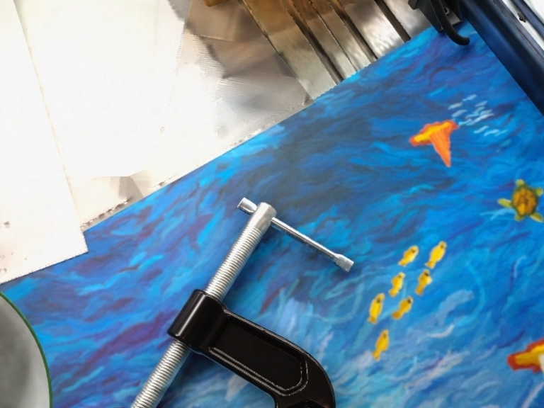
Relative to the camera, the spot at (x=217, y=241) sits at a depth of 46.0cm.
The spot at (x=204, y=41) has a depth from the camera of 52.7cm.
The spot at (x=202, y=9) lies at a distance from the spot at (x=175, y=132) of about 13.3cm.
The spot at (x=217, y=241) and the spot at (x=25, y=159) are 17.7cm apart.
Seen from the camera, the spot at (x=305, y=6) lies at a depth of 54.6cm.
